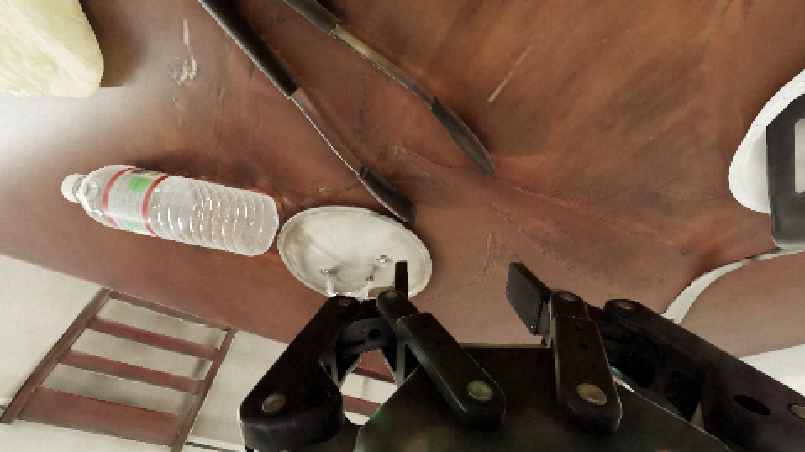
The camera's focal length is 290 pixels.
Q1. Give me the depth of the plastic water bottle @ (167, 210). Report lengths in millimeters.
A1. About 266 millimeters.

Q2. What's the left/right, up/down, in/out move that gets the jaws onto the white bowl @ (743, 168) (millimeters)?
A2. I'd say 199 millimeters to the right, 54 millimeters up and 53 millimeters forward.

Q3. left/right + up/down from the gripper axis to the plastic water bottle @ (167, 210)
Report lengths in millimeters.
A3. In the gripper's frame, pointing the fingers straight at the plastic water bottle @ (167, 210) calls for a shift of 242 millimeters to the left and 12 millimeters up.

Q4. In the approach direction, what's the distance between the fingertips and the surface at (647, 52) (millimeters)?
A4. Approximately 60 millimeters.

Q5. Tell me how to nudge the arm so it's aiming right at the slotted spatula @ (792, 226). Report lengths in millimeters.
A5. Translate 238 millimeters to the right and 17 millimeters up.

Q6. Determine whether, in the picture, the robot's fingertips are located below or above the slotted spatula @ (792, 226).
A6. The robot's fingertips appear below the slotted spatula @ (792, 226) in the picture.

